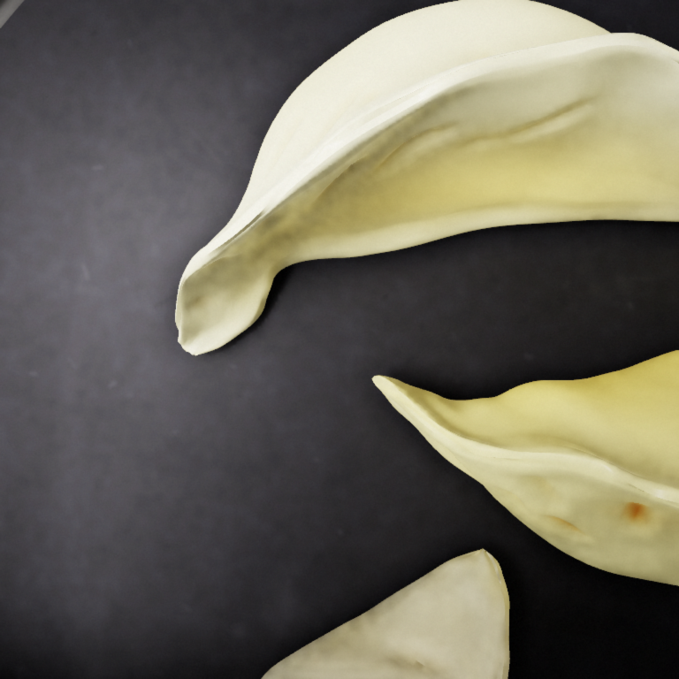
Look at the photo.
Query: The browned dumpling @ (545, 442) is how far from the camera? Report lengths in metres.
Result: ~0.063 m.
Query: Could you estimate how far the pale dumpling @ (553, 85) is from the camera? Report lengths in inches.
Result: ~2.2 in.
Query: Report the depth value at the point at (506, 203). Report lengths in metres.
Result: ~0.079 m.
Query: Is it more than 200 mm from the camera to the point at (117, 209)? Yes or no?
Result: No.
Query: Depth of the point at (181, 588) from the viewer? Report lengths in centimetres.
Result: ~8.8 cm.
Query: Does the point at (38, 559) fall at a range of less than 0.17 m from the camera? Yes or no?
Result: Yes.
